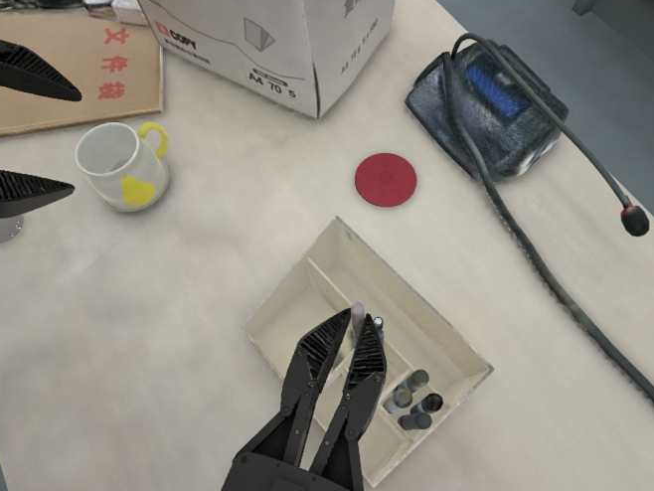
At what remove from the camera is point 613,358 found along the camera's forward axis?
1.658ft

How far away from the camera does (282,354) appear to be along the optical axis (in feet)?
1.75

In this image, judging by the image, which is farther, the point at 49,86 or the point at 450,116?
the point at 450,116

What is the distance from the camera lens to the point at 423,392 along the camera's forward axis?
44.8 cm

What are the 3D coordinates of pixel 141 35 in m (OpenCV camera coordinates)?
(-0.318, -0.361, 0.763)

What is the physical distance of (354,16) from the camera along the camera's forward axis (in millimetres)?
604

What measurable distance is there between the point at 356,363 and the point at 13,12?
0.89 m

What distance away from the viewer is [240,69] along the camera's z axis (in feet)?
2.19

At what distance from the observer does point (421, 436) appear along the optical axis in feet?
1.35

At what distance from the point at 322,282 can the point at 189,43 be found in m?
0.46

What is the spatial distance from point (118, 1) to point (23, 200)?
0.57 metres

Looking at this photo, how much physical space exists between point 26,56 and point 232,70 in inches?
13.60

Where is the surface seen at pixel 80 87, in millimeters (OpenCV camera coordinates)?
(-394, -251, 710)

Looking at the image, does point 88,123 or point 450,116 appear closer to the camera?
point 450,116

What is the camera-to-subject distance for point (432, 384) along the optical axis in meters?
0.51

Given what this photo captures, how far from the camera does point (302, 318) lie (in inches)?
21.64
